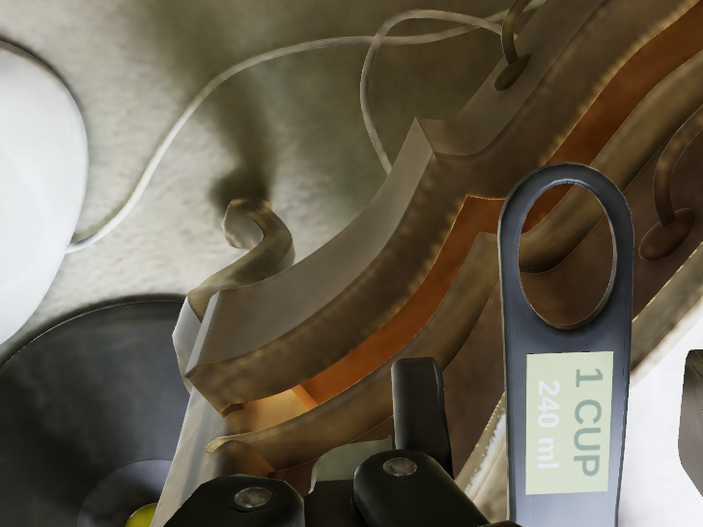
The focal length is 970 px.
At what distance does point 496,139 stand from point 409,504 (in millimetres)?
230

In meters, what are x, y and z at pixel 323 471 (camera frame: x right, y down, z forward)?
(-0.004, 0.029, 0.132)

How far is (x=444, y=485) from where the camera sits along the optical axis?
116mm

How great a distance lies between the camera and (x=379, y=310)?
0.344 m

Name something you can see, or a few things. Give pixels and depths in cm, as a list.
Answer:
- black measuring cup [582,434]: 16.6 cm

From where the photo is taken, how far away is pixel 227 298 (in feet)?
1.385

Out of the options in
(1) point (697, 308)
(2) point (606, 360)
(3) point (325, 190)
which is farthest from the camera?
(3) point (325, 190)

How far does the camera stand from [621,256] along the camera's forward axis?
0.160 metres

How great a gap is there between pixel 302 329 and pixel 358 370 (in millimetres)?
91

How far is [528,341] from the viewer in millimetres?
163

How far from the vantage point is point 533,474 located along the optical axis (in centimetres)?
16.7

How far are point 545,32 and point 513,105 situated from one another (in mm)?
42

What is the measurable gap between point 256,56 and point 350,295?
1.350 feet

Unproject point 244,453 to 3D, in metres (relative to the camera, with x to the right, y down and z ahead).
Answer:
(-0.037, 0.065, 0.335)

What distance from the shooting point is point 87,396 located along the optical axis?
2.497 ft

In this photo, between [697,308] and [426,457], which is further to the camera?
[697,308]

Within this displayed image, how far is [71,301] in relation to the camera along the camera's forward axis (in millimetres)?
776

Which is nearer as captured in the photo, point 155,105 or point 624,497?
point 624,497
